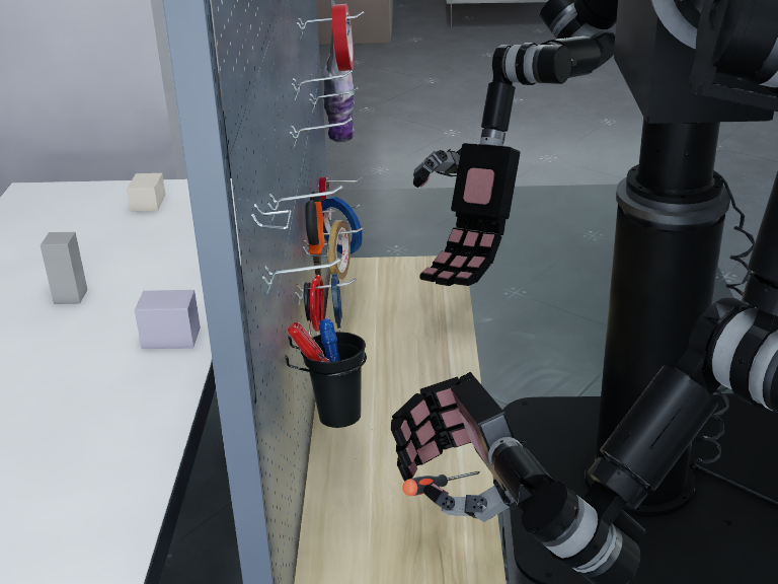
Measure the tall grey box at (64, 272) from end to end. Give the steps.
Actual size: about 13.5 cm
Edge pixels: (56, 232), (71, 304)
Size in pixels = sqrt((71 - 56)^2 + (304 - 232)^2) = 74 px
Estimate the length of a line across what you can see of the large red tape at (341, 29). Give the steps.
Actual size: about 10.9 cm
Edge pixels: (339, 4), (345, 70)
Size in pixels = sqrt((345 - 339)^2 + (70 - 4)^2) = 66 px
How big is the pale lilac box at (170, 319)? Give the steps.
Actual size: about 11.2 cm
Edge pixels: (135, 319), (199, 319)
Size in pixels = 199 - 135 = 64 px
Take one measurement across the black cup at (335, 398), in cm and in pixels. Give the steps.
Actual size: about 6.6 cm
Edge pixels: (316, 400), (361, 396)
Size in pixels = sqrt((361 - 316)^2 + (400 - 396)^2) = 45 px
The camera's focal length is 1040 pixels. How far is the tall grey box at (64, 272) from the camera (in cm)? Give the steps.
Distance from the camera = focal length * actual size / size in pixels = 1040 * 13.5 / 74 = 189.7 cm
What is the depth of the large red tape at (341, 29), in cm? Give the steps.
Distance from the camera = focal length * actual size / size in pixels = 1040 * 10.9 / 66 = 171.8 cm
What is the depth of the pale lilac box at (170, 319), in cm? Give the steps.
Distance from the camera = focal length * actual size / size in pixels = 1040 * 11.2 / 64 = 182.0 cm
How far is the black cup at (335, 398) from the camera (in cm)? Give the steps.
Distance from the camera = focal length * actual size / size in pixels = 1040 * 6.6 / 45 = 152.5 cm
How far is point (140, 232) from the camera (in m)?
2.16
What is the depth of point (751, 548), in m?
1.79
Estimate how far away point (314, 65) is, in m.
2.04
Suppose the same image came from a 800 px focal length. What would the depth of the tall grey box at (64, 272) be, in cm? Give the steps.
Distance from the camera = focal length * actual size / size in pixels = 800 * 13.5 / 74 = 145.9 cm
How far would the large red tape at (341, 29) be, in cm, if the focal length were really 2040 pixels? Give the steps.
Distance from the camera = focal length * actual size / size in pixels = 2040 * 10.9 / 66 = 336.9 cm
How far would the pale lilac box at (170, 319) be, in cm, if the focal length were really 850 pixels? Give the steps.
Distance from the camera = focal length * actual size / size in pixels = 850 * 11.2 / 64 = 148.8 cm
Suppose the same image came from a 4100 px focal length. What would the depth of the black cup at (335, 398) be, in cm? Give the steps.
Distance from the camera = focal length * actual size / size in pixels = 4100 * 6.6 / 45 = 601.3 cm
